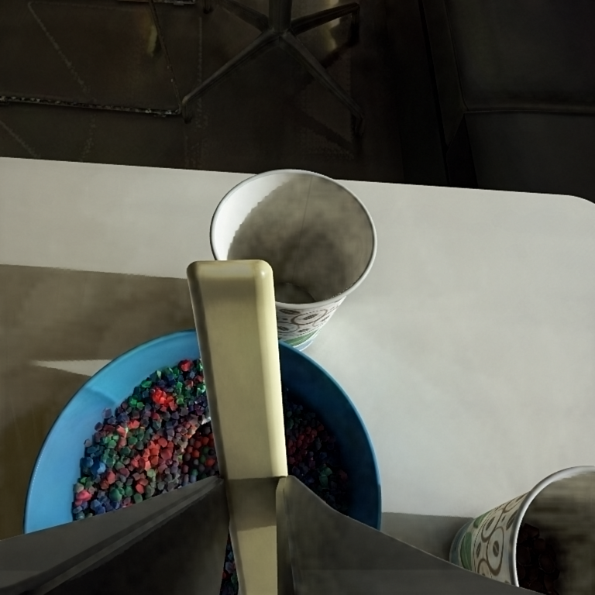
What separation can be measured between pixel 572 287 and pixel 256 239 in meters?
0.264

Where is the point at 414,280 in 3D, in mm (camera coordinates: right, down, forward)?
(93, -14, 390)

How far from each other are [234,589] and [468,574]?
264 mm

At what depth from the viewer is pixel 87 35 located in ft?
5.227

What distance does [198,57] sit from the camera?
158.3cm

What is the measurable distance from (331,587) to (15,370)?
36.2 cm

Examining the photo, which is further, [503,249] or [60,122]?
[60,122]

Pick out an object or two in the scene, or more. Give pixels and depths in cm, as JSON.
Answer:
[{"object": "chair", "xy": [159, 114], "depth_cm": 145.0}, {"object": "cream spoon", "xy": [251, 383], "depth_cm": 7.3}, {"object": "blue bowl", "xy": [49, 506], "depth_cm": 24.7}]

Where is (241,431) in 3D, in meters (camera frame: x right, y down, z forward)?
(-0.009, 0.022, 0.080)

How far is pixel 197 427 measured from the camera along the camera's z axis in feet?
0.946

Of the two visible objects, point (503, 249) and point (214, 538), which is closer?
point (214, 538)

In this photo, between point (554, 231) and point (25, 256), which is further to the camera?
point (554, 231)

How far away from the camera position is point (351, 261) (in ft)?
0.979

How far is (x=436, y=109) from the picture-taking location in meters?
1.034

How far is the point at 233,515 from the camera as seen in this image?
0.306 ft

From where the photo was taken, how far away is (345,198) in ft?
0.924

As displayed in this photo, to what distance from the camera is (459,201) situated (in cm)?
42.9

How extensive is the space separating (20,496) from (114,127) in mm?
1334
